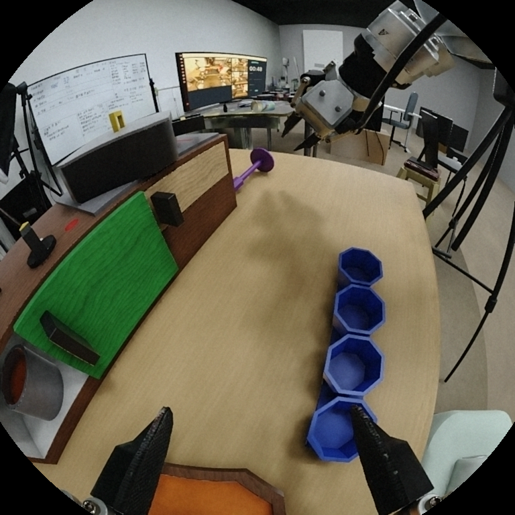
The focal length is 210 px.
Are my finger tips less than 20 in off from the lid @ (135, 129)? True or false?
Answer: true
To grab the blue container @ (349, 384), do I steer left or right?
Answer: right
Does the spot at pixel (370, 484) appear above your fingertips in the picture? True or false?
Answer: false
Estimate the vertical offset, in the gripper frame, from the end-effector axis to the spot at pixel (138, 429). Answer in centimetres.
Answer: down: 7.4 cm
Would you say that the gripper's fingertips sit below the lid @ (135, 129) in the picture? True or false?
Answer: true
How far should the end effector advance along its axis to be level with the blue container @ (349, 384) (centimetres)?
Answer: 4.1 cm
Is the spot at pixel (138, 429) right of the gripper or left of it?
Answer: left
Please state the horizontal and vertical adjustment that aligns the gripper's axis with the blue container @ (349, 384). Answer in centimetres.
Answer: right: 6.9 cm and down: 3.5 cm
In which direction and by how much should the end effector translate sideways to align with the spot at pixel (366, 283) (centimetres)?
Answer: right: 9.5 cm
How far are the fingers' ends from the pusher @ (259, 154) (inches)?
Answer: 14.9 in
